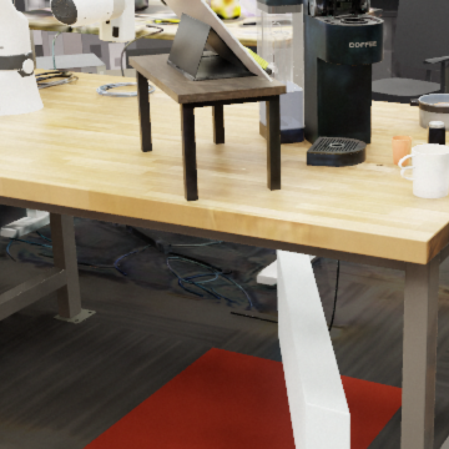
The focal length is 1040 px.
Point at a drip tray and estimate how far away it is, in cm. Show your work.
Location: (317, 152)
Opposite edges: (307, 152), (366, 152)
Apparent size = 366 - 307 = 59 px
True size ≈ 12.1 cm
Depth = focal length × true size / apparent size = 1040 × 12.1 / 59 = 213.3 cm
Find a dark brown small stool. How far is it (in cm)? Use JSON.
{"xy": [210, 96], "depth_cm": 180.4}
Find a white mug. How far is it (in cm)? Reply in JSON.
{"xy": [425, 166], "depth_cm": 184.2}
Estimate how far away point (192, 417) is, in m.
2.597
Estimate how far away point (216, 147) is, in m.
2.207
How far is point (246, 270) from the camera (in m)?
3.525
